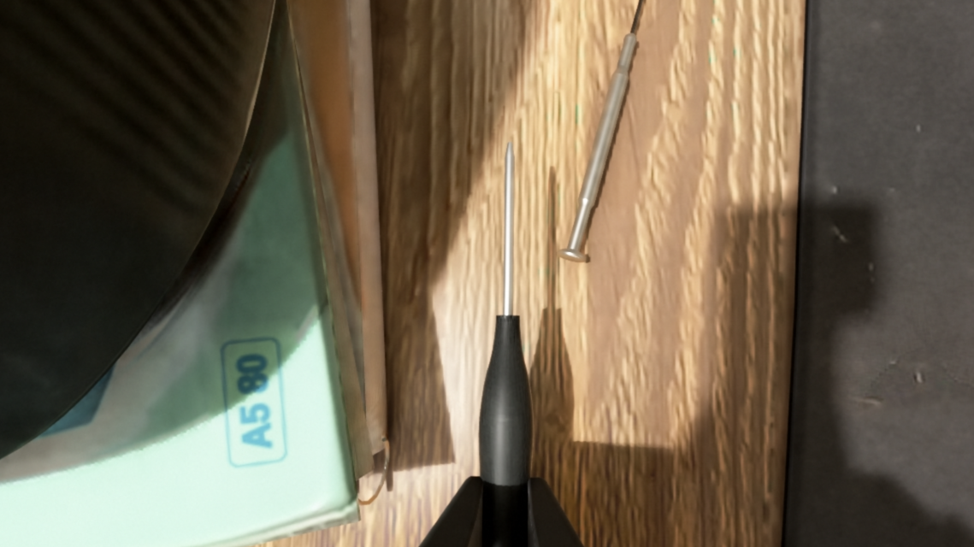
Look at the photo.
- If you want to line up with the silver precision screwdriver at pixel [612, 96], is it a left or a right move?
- Right
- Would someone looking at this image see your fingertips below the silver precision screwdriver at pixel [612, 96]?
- Yes
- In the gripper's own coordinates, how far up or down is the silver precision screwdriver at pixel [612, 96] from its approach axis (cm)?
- 7.1 centimetres up
